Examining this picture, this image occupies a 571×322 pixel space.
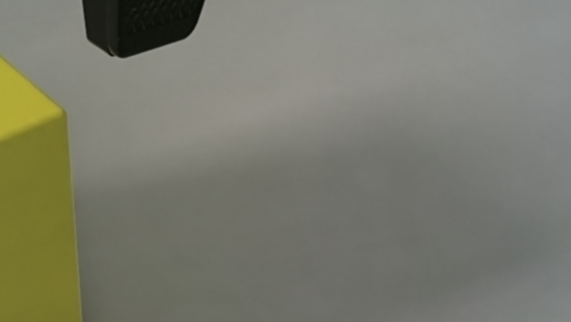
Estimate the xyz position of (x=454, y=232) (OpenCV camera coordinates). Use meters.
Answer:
(0.031, 0.013, 0.784)

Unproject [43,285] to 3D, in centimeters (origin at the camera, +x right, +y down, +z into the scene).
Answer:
(-4.2, 2.1, 73.0)

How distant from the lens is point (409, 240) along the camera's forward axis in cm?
78.2

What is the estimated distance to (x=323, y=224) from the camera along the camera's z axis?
78.7 centimetres

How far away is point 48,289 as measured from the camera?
28.79 inches

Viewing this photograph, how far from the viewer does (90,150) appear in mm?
808

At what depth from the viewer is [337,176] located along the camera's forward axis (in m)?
0.799

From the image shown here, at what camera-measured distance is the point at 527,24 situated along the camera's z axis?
83.8 centimetres

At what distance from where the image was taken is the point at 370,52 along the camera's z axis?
2.728 feet

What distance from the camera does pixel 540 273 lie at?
77.3 centimetres

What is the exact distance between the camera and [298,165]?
0.802m

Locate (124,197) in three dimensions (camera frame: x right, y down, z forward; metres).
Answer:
(-0.030, 0.007, 0.795)

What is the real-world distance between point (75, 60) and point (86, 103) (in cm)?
1.5
